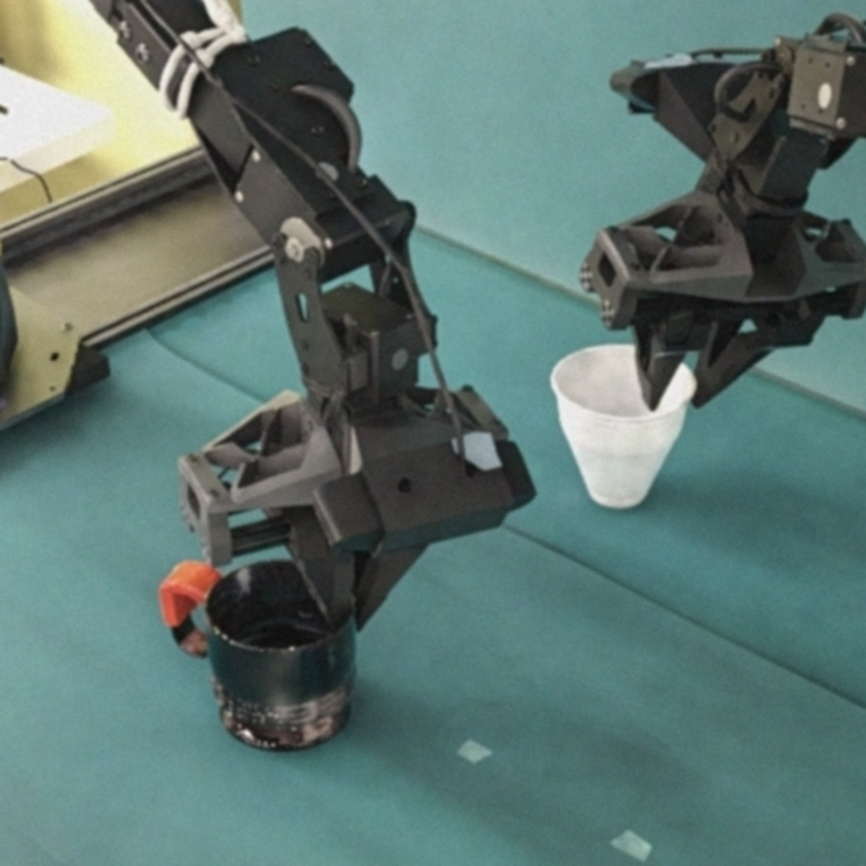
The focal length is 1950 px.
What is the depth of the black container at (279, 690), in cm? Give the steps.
Real span ≈ 9.3 cm
Edges: (255, 561), (262, 750)
Span in the image = √((262 − 255)² + (750 − 561)²) = 189 px
Depth = focal length × real span ÷ span in the image = 1950 × 9.3 ÷ 189 = 96.0 cm
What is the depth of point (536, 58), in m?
1.290
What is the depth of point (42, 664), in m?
1.022
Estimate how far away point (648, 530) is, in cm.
108.6
